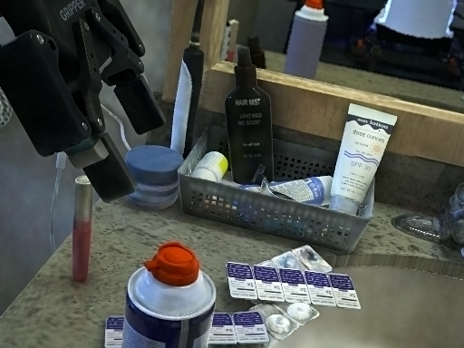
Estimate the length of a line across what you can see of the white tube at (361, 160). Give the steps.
Actual size: about 5.1 cm
Edge pixels: (338, 155), (378, 165)
Size in pixels = sqrt((378 - 338)^2 + (165 - 155)^2) = 41 px
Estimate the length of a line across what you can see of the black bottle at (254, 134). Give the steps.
Actual size: about 5.8 cm
Edge pixels: (227, 137), (271, 133)
Size in pixels = sqrt((271 - 227)^2 + (137 - 133)^2) = 44 px
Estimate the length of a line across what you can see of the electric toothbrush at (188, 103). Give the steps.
Actual size: about 2.8 cm
Edge pixels: (175, 102), (198, 105)
Size in pixels = sqrt((198 - 175)^2 + (105 - 102)^2) = 23 px
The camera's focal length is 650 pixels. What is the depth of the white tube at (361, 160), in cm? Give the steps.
Distance = focal length * actual size / size in pixels = 650 * 5.1 / 41 = 80.9 cm
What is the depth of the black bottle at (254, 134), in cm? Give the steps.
Distance = focal length * actual size / size in pixels = 650 * 5.8 / 44 = 85.7 cm
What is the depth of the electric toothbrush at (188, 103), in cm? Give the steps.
Distance = focal length * actual size / size in pixels = 650 * 2.8 / 23 = 79.1 cm
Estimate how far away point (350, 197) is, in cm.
78.9
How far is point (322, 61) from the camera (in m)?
0.83
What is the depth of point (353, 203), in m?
0.79
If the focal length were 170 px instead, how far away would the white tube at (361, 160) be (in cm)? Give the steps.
Distance = focal length * actual size / size in pixels = 170 * 5.1 / 41 = 21.1 cm
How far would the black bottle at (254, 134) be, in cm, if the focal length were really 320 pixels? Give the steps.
Distance = focal length * actual size / size in pixels = 320 * 5.8 / 44 = 42.2 cm
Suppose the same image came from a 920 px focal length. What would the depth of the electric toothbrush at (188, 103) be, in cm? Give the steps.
Distance = focal length * actual size / size in pixels = 920 * 2.8 / 23 = 112.0 cm
